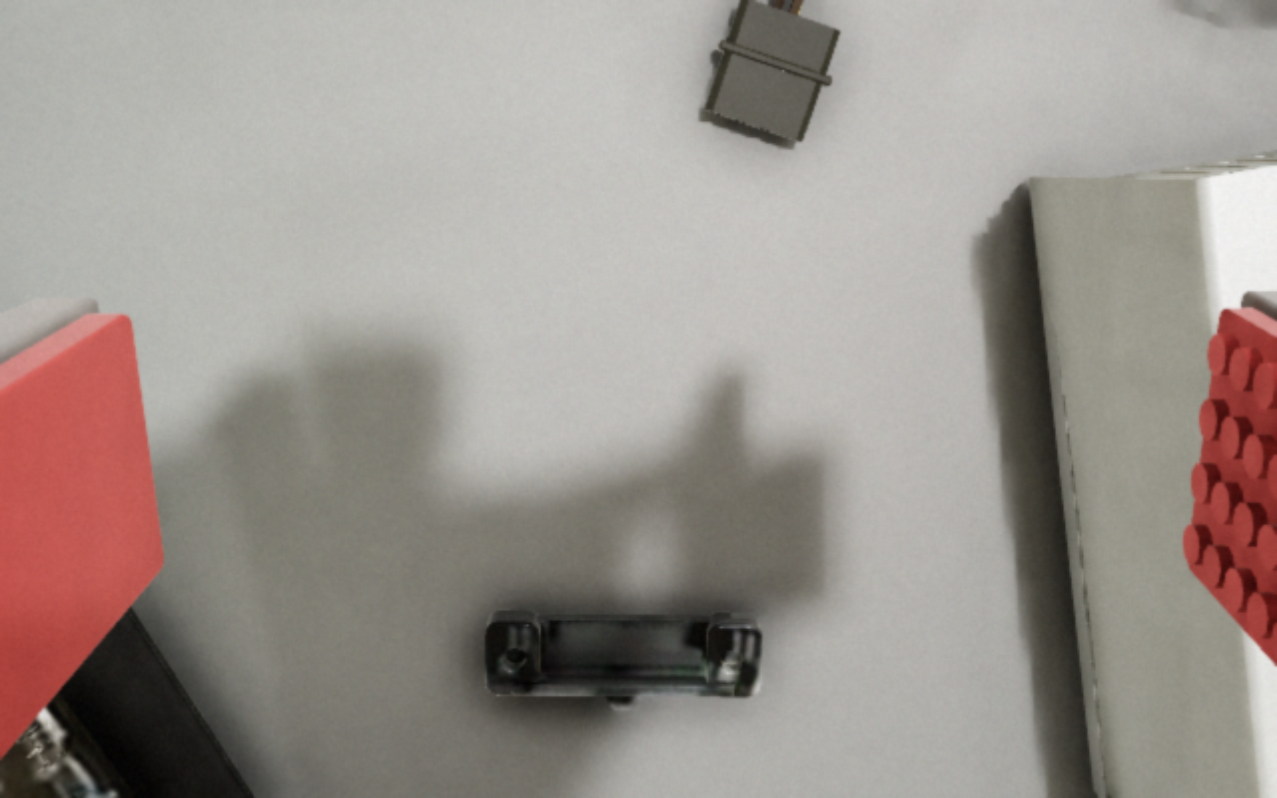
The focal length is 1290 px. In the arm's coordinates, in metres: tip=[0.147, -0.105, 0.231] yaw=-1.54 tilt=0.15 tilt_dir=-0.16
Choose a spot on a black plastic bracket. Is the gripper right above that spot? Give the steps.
Black plastic bracket: pixel (601, 667)
Where the gripper would land: (640, 266)
Error right in the picture ≈ -0.009 m
Error up in the picture ≈ -0.088 m
Picture right, in the arm's axes = (cos(yaw), sin(yaw)) = (cos(-1.54), sin(-1.54)) = (0.031, -1.000)
Picture up, in the arm's axes = (-sin(yaw), cos(yaw)) = (1.000, 0.031)
Move = error right * picture right + error up * picture up = -0.009 * (0.031, -1.000) + (-0.088) * (1.000, 0.031) = (-0.088, 0.006) m
Target = tip + move = (0.147, -0.105) + (-0.088, 0.006) = (0.059, -0.099) m
Length of the move = sqrt((-0.088)^2 + 0.006^2) = 0.088 m
Lined up (within 0.02 m)? 0.088 >= 0.02, so no
